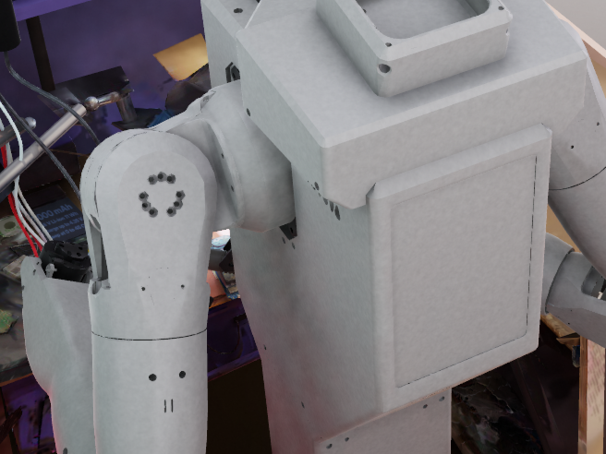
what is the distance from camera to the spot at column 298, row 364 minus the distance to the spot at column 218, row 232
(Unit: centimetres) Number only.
-61
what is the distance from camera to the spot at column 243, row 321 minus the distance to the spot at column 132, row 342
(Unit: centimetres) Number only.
77
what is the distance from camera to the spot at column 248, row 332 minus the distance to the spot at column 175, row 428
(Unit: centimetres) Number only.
77
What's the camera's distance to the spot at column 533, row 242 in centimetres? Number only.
130
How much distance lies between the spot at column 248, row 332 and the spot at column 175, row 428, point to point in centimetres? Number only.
77
